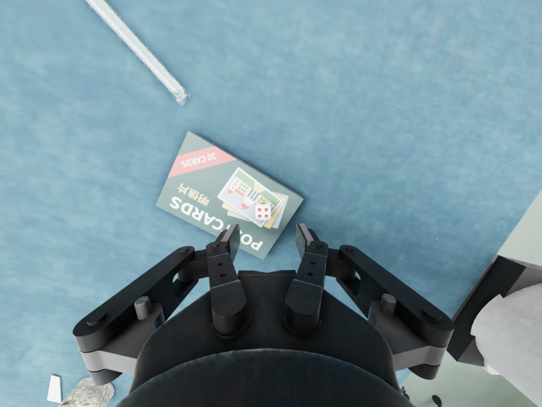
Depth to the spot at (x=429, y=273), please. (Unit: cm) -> About 23.8 cm.
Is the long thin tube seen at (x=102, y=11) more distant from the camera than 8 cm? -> Yes.
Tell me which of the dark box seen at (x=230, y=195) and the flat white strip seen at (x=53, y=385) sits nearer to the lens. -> The dark box.
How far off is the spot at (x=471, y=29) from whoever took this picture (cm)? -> About 16.6 cm.
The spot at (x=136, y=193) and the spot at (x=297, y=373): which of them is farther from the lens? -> The spot at (x=136, y=193).
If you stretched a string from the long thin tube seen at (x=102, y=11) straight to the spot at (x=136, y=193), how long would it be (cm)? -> About 17.4 cm.
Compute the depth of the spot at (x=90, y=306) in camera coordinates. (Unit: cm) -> About 24.6 cm.
